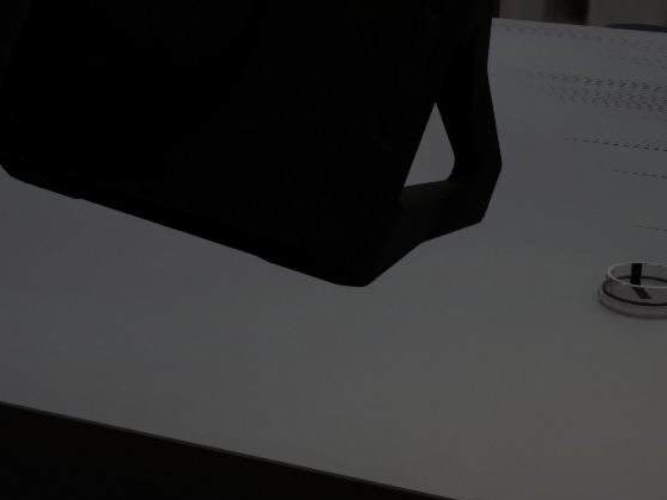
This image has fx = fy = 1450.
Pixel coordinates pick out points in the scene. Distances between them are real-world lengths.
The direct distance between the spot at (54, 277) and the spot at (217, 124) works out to 272 mm.
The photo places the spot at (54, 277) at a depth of 478 mm.
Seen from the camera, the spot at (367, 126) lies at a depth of 210 mm.
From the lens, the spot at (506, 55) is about 877 mm away.
